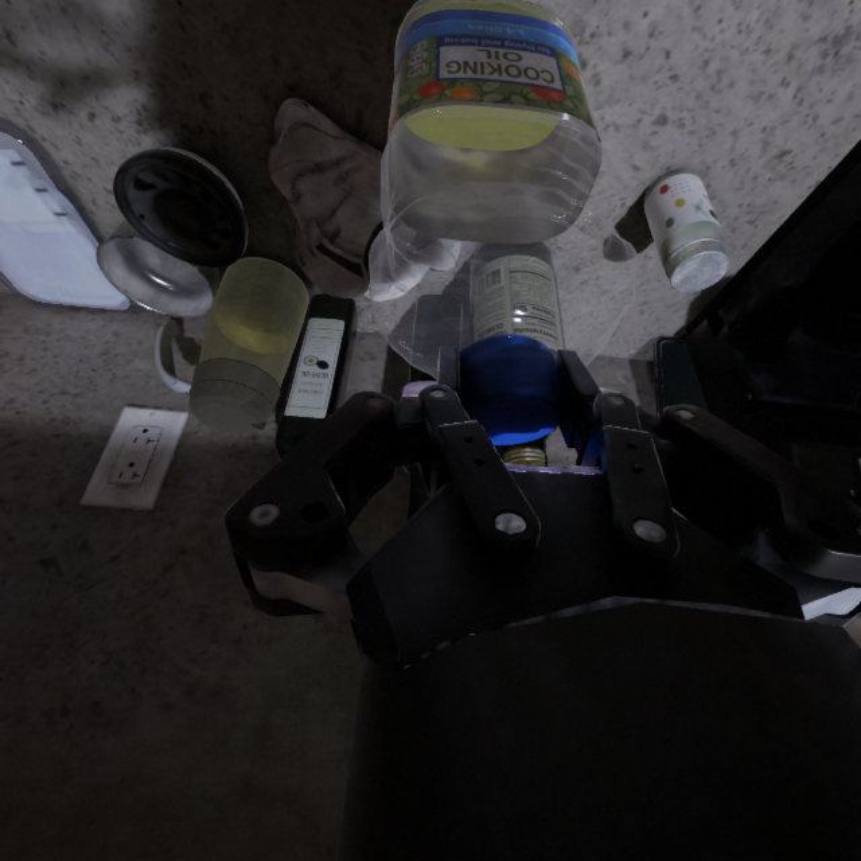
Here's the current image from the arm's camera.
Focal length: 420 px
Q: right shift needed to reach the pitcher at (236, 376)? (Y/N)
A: N
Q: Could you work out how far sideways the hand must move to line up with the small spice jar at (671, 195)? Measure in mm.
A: 166 to the right
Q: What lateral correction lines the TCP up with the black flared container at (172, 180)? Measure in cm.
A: 24.0 to the left
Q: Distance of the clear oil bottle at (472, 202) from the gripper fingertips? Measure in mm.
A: 66
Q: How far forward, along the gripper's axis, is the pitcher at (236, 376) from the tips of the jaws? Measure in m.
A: 0.196
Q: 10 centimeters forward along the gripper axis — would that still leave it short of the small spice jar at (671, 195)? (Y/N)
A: Y
